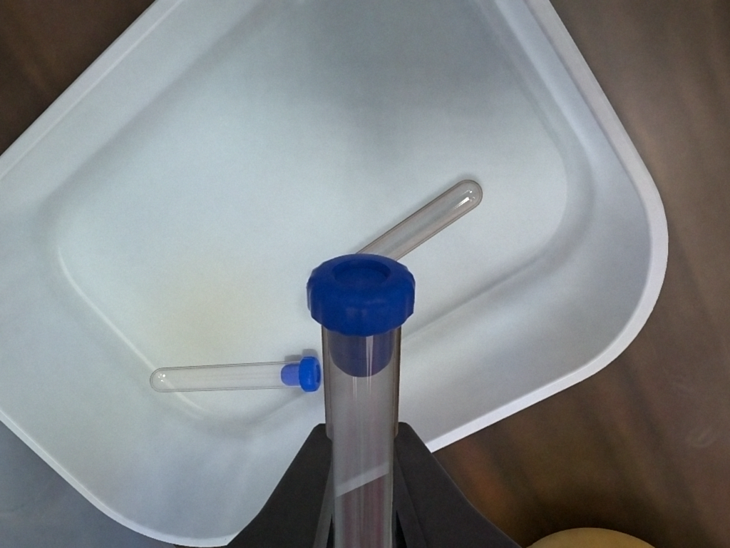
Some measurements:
Question: Does the blue capped test tube at (260, 377) appear closer to the camera than the surface at (415, 494) in this picture?
Answer: no

Question: Does the surface at (207, 351) appear closer to the camera than the surface at (519, 247) in this picture?
Answer: no

Question: Does the surface at (242, 304) appear closer to the camera than the surface at (37, 173) in this picture?
Answer: no

Question: Does the surface at (588, 190) appear closer to the camera than the surface at (562, 500) in this picture?
Answer: yes

